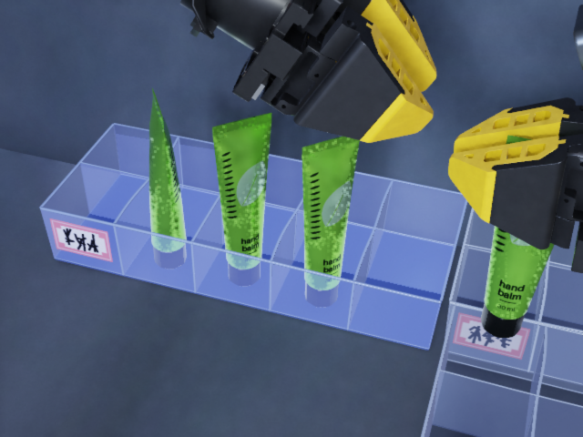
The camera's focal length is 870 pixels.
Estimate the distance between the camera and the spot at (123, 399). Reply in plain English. Somewhere near 0.607 m.
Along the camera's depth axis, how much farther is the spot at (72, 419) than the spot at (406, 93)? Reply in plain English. About 0.153 m further away.
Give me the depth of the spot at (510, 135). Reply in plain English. Depth: 0.492 m.
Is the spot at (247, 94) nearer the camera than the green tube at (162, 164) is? yes
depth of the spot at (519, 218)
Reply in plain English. Estimated at 0.475 m.
